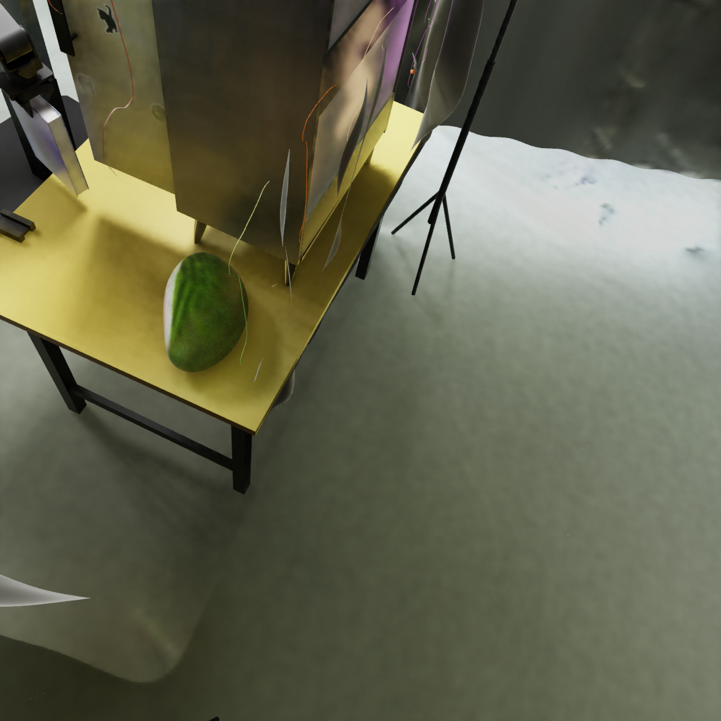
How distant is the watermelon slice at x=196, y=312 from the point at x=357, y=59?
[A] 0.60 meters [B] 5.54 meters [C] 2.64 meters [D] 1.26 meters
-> A
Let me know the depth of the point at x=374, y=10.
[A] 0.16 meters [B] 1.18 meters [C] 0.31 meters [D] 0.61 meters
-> B
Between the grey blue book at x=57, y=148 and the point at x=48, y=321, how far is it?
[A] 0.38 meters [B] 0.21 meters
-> A
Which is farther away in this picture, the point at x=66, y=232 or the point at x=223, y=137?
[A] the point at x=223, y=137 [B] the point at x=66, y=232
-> B
